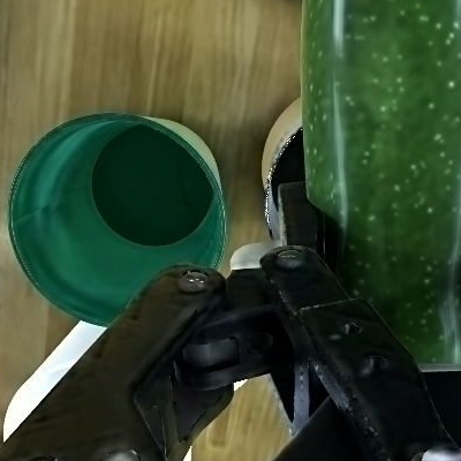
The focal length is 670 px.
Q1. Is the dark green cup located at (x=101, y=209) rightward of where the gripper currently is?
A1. Nope.

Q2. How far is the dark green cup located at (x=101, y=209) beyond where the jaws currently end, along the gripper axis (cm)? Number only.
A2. 11.3

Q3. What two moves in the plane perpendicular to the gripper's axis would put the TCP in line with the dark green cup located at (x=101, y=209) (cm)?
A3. left: 10.0 and down: 5.5

